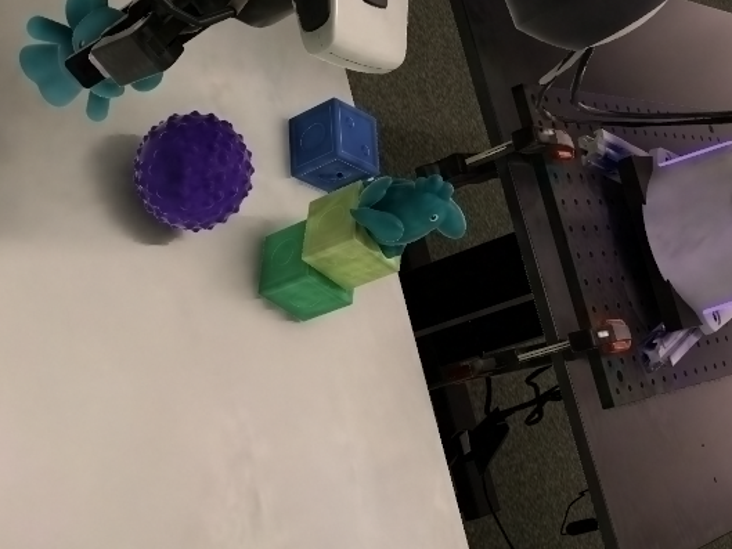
<question>Between the teal toy @ (429,202) and the light green block @ (349,268), how far is it, in millimetres?</question>
<answer>91 mm</answer>
<question>The light green block @ (349,268) is it farther from camera than the spot at pixel (729,206)? (Y/N)</question>
<answer>N</answer>
<question>Range to the teal toy @ (429,202), in millimetres?</question>
<answer>962 mm</answer>
